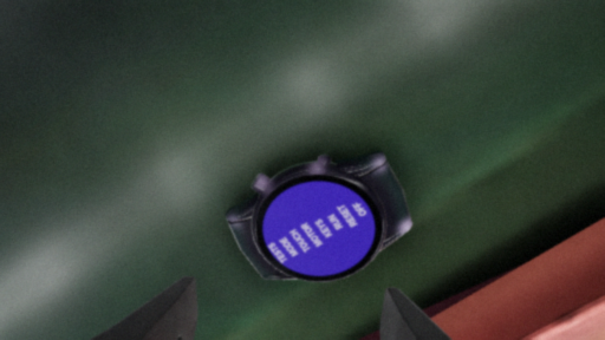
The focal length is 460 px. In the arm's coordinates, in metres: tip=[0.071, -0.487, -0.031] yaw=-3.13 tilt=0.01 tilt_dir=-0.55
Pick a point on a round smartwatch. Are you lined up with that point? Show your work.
Round smartwatch: pixel (304, 204)
Spot straight below the gripper: (294, 239)
Gap right in the picture ≈ 0.002 m
Gap up in the picture ≈ 0.013 m
Picture right, in the arm's axes = (cos(yaw), sin(yaw)) = (cos(-3.13), sin(-3.13)) = (-1.000, -0.012)
Picture up, in the arm's axes = (-sin(yaw), cos(yaw)) = (0.012, -1.000)
Move = gap right × picture right + gap up × picture up = 0.002 × (-1.000, -0.012) + 0.013 × (0.012, -1.000) = (-0.002, -0.013) m
Goal = tip + move = (0.071, -0.487) + (-0.002, -0.013) = (0.069, -0.500) m
Length of the move = √((-0.002)² + (-0.013)²) = 0.013 m
Lined up (within 0.02 m)? 0.013 < 0.02, so yes
